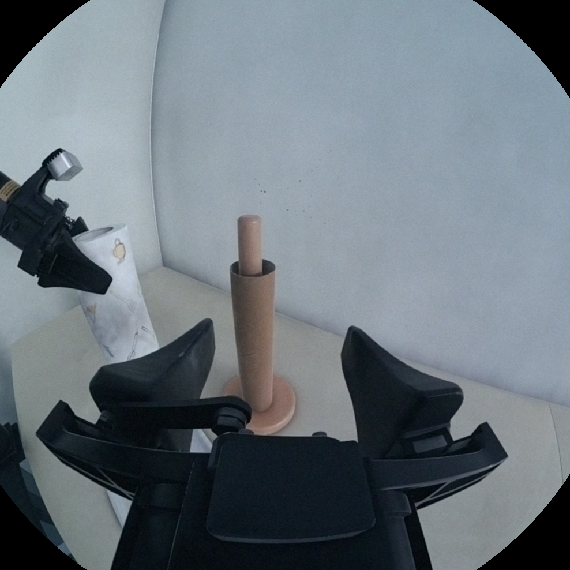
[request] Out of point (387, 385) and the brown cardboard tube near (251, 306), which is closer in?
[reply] Of point (387, 385) and the brown cardboard tube near (251, 306), the one in front from the camera's view is point (387, 385).
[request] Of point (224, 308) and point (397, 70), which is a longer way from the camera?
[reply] From the camera's viewpoint, the farther of point (224, 308) and point (397, 70) is point (224, 308).
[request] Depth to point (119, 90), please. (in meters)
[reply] The scene depth at point (119, 90) is 0.470 m.
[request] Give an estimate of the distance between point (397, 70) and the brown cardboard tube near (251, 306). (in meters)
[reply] From point (397, 70) to the brown cardboard tube near (251, 306) it is 0.467 m.
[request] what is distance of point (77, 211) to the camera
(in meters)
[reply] The photo places point (77, 211) at a depth of 0.530 m.
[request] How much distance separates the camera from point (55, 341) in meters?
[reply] The camera sees point (55, 341) at a depth of 0.440 m.
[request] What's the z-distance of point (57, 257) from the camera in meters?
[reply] Seen from the camera, point (57, 257) lies at a depth of 0.144 m.
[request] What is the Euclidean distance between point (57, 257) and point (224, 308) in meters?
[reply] Measured point to point, point (57, 257) and point (224, 308) are 0.517 m apart.
